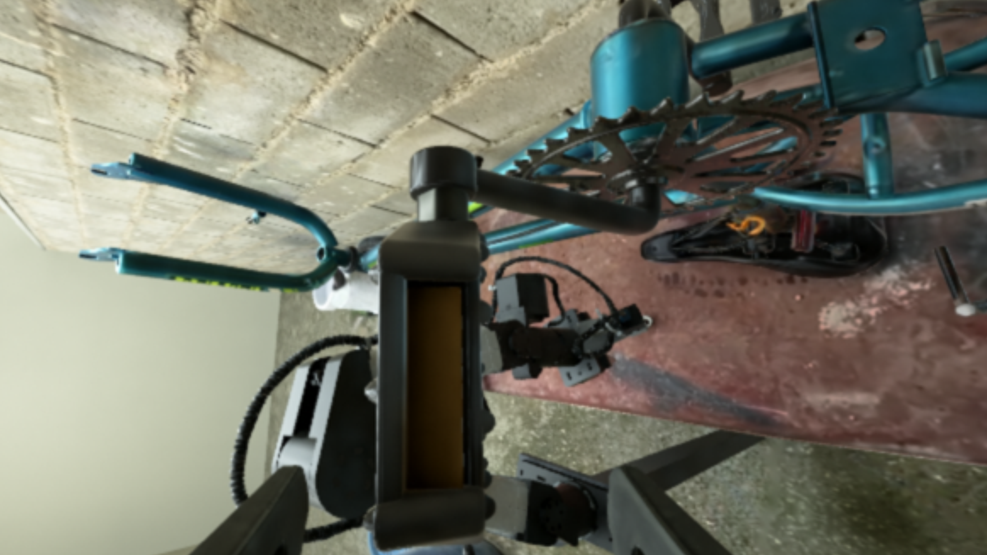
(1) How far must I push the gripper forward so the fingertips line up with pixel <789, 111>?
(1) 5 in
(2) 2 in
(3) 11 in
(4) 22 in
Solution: (1)
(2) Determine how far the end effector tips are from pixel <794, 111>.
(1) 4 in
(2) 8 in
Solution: (2)
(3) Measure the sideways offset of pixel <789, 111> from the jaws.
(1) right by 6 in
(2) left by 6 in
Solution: (1)
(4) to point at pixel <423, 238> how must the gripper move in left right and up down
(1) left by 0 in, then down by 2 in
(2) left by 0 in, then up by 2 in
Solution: (2)
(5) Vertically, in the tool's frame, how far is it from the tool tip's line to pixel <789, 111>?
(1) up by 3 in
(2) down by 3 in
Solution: (1)
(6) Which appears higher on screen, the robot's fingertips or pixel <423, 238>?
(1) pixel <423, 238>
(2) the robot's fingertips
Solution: (1)
